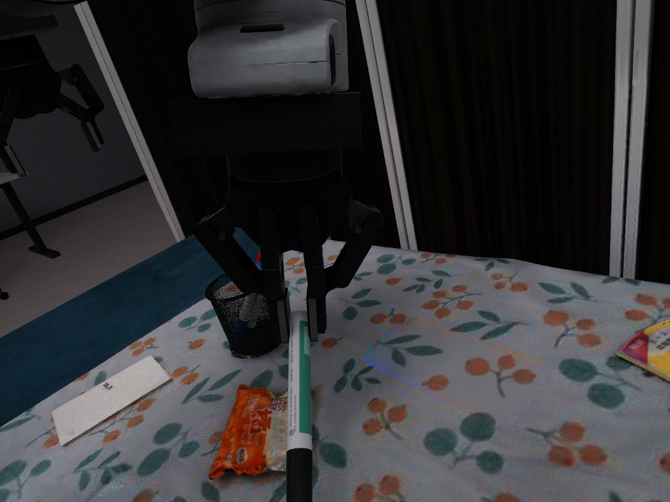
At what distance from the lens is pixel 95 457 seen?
0.51 m

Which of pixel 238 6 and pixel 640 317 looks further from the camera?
pixel 640 317

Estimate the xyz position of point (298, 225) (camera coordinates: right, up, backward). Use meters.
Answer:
(-0.025, 0.017, -0.299)

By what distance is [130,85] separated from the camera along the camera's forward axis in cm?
112.1

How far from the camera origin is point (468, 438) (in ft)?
1.36

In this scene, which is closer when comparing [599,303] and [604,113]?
[599,303]

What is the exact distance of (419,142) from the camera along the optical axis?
1015 millimetres

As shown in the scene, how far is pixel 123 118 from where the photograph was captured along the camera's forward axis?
1.13m

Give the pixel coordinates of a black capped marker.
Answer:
[298,321]

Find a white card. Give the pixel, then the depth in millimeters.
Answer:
[72,421], 574 millimeters

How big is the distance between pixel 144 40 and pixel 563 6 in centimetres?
95.6

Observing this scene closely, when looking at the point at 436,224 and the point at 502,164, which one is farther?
the point at 436,224

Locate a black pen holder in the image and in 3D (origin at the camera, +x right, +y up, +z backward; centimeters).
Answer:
(256, 348), at (-10.9, -13.6, -62.2)

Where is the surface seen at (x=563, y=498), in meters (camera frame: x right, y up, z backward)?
(0.178, -0.193, -0.348)

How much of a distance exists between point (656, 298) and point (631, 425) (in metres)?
0.21

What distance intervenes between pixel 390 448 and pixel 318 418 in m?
0.09

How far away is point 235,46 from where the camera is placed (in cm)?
19.4

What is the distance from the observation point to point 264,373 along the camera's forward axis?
57.4cm

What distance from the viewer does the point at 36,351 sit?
2.557 feet

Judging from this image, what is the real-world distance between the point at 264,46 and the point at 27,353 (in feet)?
2.70
